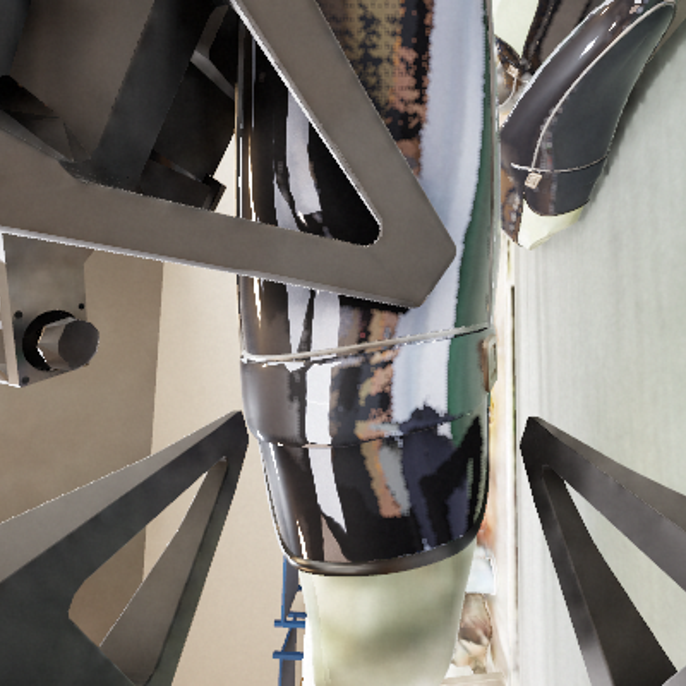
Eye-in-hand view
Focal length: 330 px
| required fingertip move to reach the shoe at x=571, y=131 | 15.5 centimeters right / 9.8 centimeters up / 24.8 centimeters forward |
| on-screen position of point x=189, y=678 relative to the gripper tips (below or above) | below |
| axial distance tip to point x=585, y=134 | 25.2 centimeters |
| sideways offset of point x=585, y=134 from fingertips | 16.9 centimeters right |
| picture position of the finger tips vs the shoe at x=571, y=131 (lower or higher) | lower |
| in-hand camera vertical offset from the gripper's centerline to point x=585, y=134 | 9.6 centimeters up |
